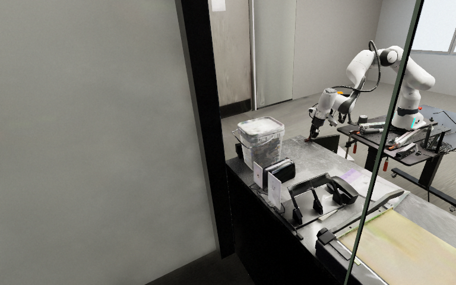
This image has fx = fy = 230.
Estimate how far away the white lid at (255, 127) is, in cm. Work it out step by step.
Real size: about 22.7 cm
Edge pixels: (241, 131), (280, 122)
Apparent size = sqrt((280 - 241)^2 + (131 - 122)^2) = 40 px
Depth = focal length * real size / apparent size = 230 * 22.7 / 40 = 130.5 cm
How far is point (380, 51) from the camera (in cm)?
141.8
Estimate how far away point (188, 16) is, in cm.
102.9
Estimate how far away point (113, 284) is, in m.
1.554
